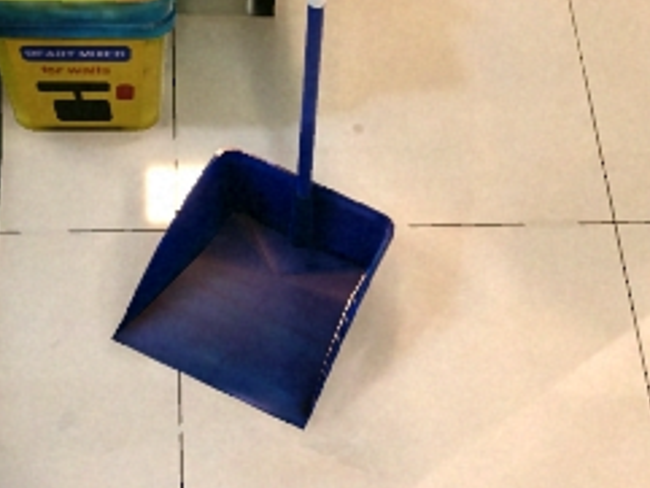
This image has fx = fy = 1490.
Checking the spot at pixel <637, 20> against the yellow container at <31, 22>, the farther from the camera turns out to be the spot at pixel <637, 20>.
The spot at pixel <648, 292> is at a depth of 1.98 m.
The camera sees the spot at pixel <198, 155> at a depth of 2.07 m.
The distance from the camera to the spot at pixel <473, 195> is 2.06 m.
The z-distance from the camera to the blue dustpan at <252, 300> is 1.94 m.
The vector from the yellow container at <31, 22> to the blue dustpan at <252, 300> has a length of 0.44 m.
The segment joining the spot at pixel <12, 198> and the spot at pixel <198, 155> has a length of 0.25 m.
